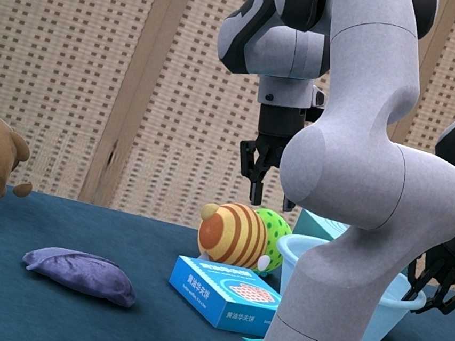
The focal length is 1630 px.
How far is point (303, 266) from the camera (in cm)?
195.5
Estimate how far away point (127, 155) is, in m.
3.363
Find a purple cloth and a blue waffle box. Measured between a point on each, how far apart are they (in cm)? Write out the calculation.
Purple cloth: pixel (102, 284), depth ≈ 223.9 cm
Blue waffle box: pixel (236, 293), depth ≈ 238.3 cm
Difference in the image plane ≈ 18.2 cm
Depth difference = 238.3 - 223.9 = 14.4 cm
Distance = √(difference in the image plane² + depth difference²) = √(18.2² + 14.4²) = 23.2 cm
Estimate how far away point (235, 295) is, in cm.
237.1
